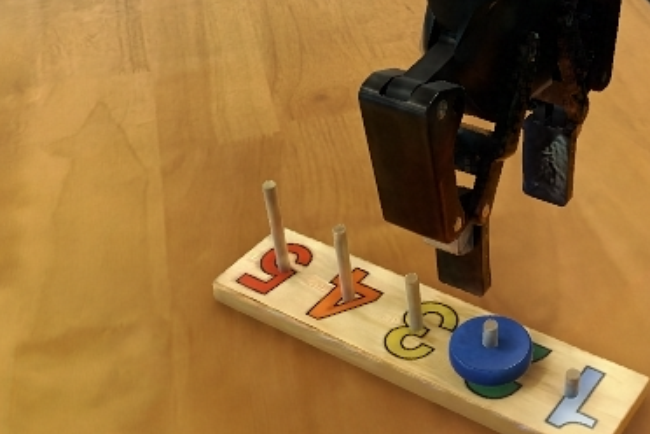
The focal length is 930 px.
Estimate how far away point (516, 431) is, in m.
0.403
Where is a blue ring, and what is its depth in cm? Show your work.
Pixel: (467, 356)
Endpoints: (449, 350), (532, 350)
Size in the image = 532 - 449 = 83 px
Actual size ~ 3.7 cm
Depth = focal length * actual size / size in the image = 930 * 3.7 / 83 = 41.5 cm
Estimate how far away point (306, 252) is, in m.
0.488
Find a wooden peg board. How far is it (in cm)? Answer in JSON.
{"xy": [385, 338], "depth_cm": 44.0}
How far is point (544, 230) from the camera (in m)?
0.514
